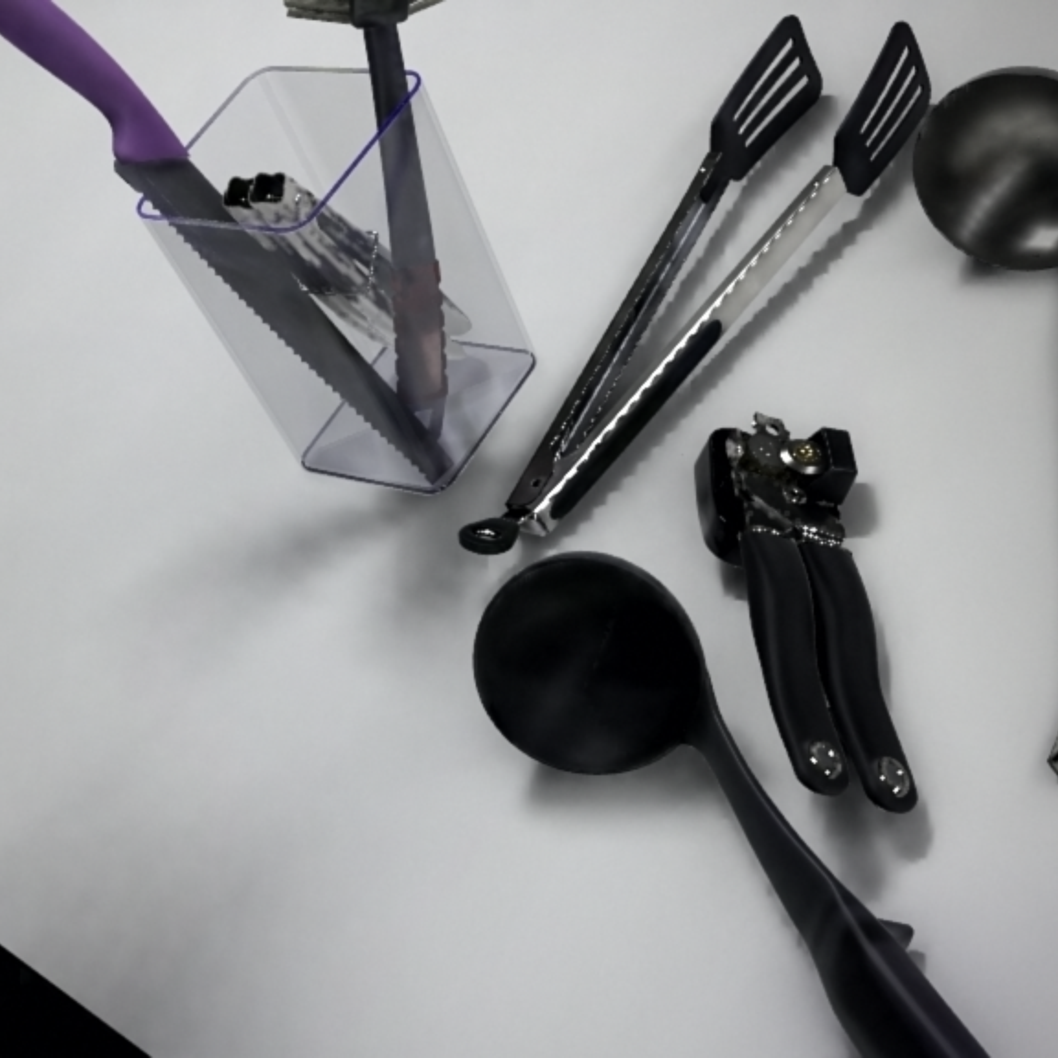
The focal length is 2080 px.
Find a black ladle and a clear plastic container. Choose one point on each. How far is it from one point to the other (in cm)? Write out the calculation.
Black ladle: at (616, 658), depth ≈ 81.3 cm
Clear plastic container: at (349, 291), depth ≈ 87.6 cm
Gap in the image plane ≈ 18.4 cm
Depth gap = 87.6 − 81.3 = 6.3 cm
Straight-line distance = √(gap in the image plane² + depth gap²) = √(18.4² + 6.3²) = 19.4 cm
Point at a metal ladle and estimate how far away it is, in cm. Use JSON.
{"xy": [1000, 122], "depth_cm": 90.5}
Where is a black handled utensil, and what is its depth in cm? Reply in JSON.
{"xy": [788, 621], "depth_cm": 76.3}
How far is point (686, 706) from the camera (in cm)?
78.5
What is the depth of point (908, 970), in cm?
65.4
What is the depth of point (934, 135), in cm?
90.1
